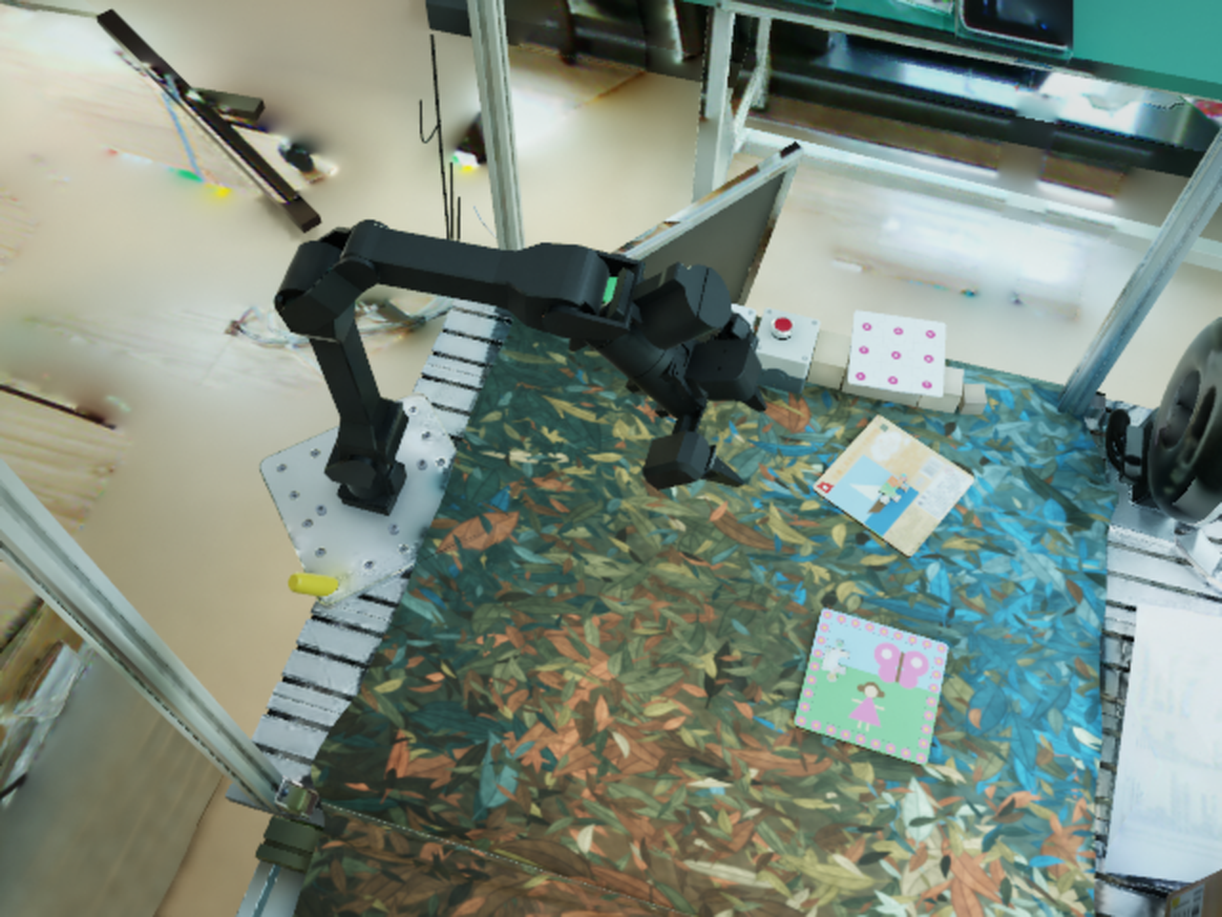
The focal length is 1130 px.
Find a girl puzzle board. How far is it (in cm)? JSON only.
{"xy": [854, 671], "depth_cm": 128.1}
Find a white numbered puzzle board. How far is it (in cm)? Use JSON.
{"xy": [886, 344], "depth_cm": 146.3}
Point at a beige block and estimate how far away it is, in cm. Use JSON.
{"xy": [827, 352], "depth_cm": 146.0}
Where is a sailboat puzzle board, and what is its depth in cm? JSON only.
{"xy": [860, 470], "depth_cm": 141.8}
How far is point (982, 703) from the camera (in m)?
1.27
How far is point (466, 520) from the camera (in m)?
1.37
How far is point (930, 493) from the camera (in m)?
1.40
